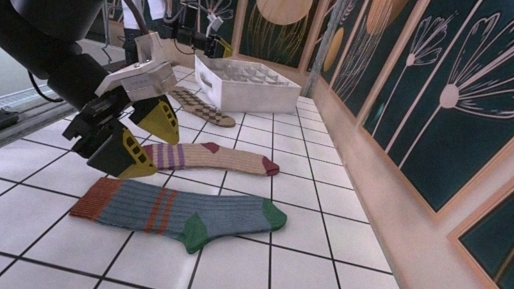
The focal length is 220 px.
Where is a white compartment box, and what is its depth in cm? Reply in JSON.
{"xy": [221, 83], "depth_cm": 66.5}
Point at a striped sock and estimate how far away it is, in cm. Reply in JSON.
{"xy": [213, 154], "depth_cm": 49.1}
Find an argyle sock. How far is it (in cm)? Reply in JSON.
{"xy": [216, 118], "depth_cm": 64.8}
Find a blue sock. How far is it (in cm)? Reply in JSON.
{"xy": [167, 233], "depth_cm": 31.3}
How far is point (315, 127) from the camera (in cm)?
78.3
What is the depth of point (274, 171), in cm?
49.6
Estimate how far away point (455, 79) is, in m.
0.328
